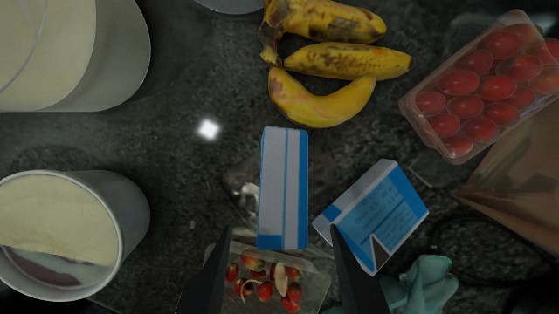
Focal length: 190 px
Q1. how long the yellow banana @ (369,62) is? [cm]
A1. It comes to about 12.9 cm.

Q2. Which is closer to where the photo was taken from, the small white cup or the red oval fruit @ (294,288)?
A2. The small white cup is closest.

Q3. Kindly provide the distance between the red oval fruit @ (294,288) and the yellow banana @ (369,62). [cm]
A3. The distance is about 27.4 cm.

